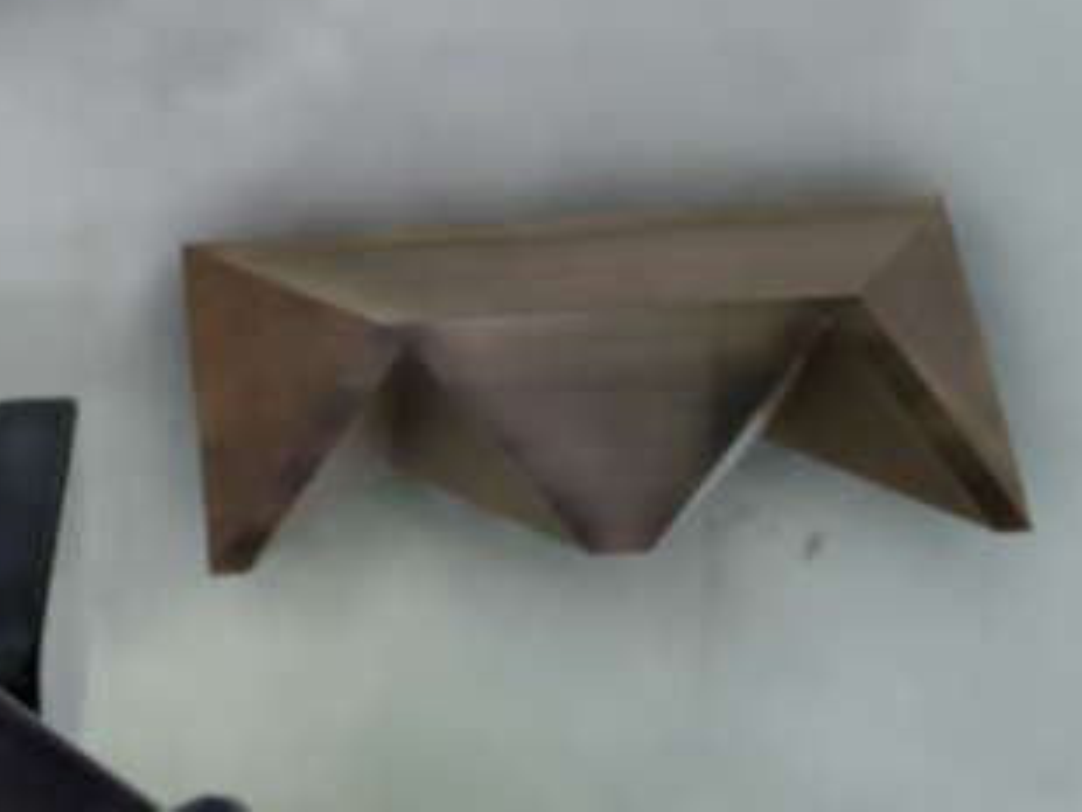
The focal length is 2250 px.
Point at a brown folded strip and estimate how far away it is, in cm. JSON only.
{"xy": [814, 313], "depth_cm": 16.8}
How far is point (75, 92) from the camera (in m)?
0.184
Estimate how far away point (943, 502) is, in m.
0.176
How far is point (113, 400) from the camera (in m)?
0.193
